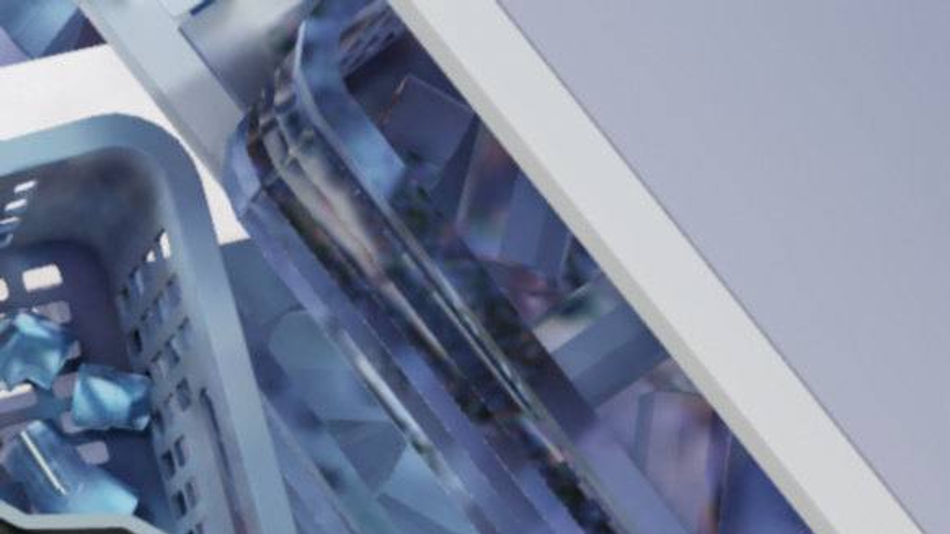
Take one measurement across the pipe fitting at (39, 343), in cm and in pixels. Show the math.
Actual size ≈ 3.1 cm
Edges: (39, 313), (39, 384)
Apparent size = 384 - 313 = 71 px
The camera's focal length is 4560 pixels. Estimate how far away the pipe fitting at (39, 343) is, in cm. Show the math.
Distance = focal length × actual size / apparent size = 4560 × 3.1 / 71 = 199.1 cm
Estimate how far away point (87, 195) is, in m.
1.95
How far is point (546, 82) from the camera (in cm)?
156.0
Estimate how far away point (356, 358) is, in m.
1.95
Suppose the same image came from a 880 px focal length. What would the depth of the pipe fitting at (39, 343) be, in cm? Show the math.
Distance = focal length × actual size / apparent size = 880 × 3.1 / 71 = 38.4 cm
